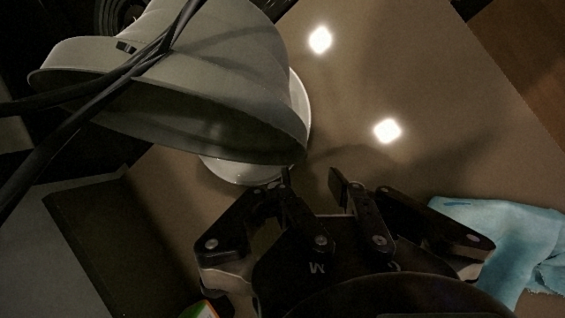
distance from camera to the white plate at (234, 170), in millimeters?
287 mm
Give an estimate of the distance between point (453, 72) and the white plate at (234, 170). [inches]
13.0 in
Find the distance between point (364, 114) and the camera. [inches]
9.6 in
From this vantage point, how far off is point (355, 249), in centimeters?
7.7 cm
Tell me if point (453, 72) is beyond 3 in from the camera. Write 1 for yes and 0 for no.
1
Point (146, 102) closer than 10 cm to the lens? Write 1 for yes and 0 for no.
0
